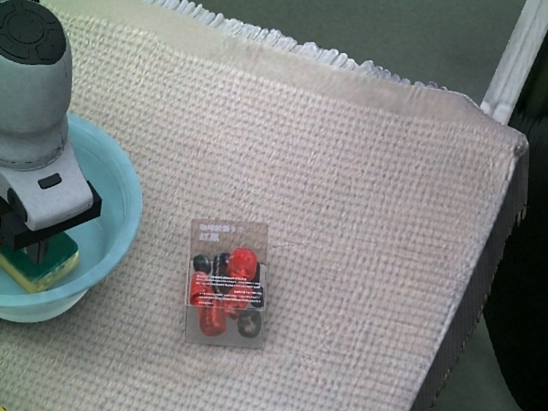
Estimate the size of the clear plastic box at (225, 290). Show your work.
True size ≈ 13.0 cm
Endpoints: (222, 344), (230, 220)
Size in pixels = sqrt((230 - 222)^2 + (344 - 220)^2) = 124 px
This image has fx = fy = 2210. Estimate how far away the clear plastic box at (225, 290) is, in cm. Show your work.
Distance = focal length * true size / size in pixels = 2210 * 13.0 / 124 = 231.7 cm
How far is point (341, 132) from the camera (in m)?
2.49
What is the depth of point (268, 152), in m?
2.47
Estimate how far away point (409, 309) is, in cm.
236.8
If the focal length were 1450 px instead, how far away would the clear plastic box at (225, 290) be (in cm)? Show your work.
Distance = focal length * true size / size in pixels = 1450 * 13.0 / 124 = 152.0 cm
